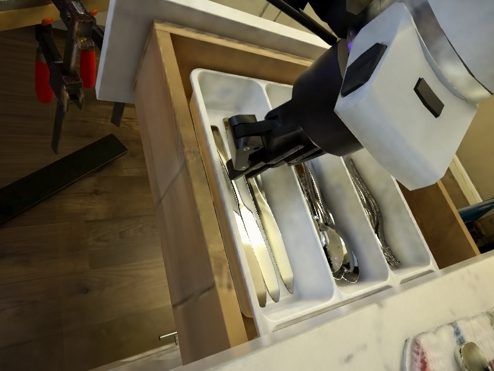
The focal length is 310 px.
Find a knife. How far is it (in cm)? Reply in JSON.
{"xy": [267, 268], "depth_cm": 33.6}
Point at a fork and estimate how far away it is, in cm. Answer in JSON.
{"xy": [383, 242], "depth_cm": 44.4}
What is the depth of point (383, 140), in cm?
14.6
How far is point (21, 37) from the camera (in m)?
1.150
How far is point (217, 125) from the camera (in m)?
0.395
